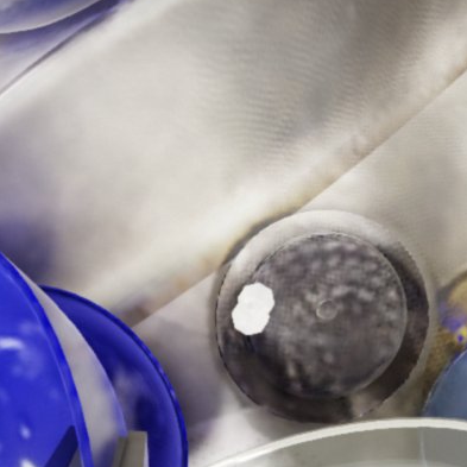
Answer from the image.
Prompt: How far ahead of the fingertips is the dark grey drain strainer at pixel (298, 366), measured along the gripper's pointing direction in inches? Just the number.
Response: 2.4

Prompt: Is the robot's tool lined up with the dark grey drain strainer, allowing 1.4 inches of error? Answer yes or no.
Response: No.

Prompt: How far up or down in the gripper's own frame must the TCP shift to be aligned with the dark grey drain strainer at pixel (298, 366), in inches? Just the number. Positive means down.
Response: 0.4

